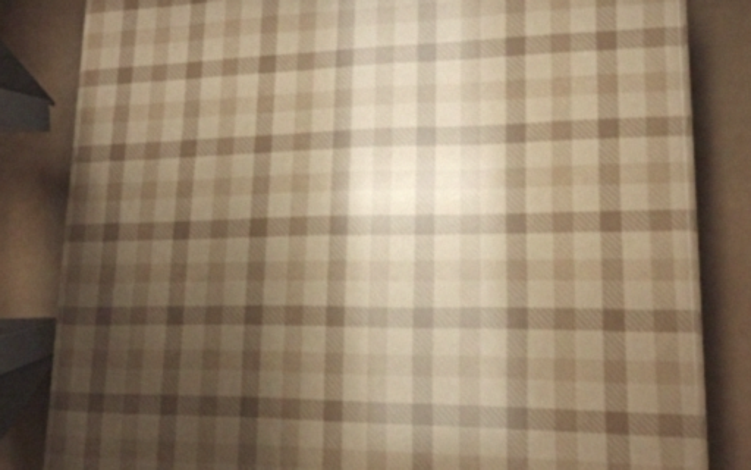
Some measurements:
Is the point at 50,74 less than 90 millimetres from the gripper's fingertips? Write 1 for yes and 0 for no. 1
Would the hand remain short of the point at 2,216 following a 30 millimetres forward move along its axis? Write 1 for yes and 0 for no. 0
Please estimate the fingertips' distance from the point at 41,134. 29 millimetres
